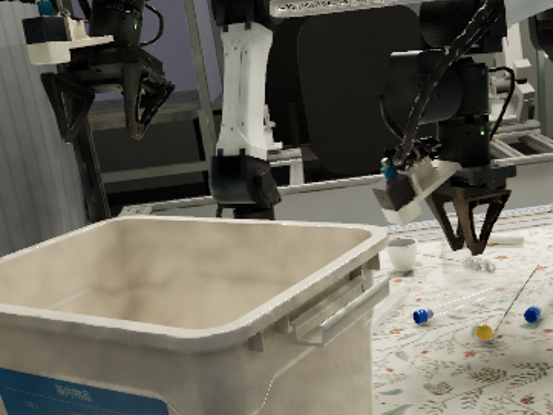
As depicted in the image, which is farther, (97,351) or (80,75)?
(80,75)

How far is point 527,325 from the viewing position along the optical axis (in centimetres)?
80.4

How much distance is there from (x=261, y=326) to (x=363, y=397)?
19.5cm

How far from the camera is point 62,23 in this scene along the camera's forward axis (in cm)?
85.2

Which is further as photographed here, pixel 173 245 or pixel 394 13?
pixel 394 13

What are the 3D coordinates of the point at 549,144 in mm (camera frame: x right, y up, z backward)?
(645, 151, -1761)

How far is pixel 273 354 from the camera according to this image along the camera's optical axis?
0.508 meters

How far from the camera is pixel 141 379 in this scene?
0.514m

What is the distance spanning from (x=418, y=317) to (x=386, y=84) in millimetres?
268

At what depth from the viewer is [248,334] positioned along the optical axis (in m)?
0.465

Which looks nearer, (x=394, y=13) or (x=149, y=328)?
(x=149, y=328)

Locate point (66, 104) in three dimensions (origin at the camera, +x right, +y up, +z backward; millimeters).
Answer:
(-356, 173, -1393)

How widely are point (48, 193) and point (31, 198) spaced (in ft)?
0.256

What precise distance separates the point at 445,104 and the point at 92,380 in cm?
42.7

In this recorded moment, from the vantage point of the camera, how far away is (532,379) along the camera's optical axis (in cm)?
68.6

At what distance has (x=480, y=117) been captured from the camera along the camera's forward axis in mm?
800

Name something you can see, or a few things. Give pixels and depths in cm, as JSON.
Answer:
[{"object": "white plastic storage box", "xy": [265, 339], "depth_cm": 49.9}, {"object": "clear tube", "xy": [449, 307], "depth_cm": 85.8}]

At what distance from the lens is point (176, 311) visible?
0.782 meters
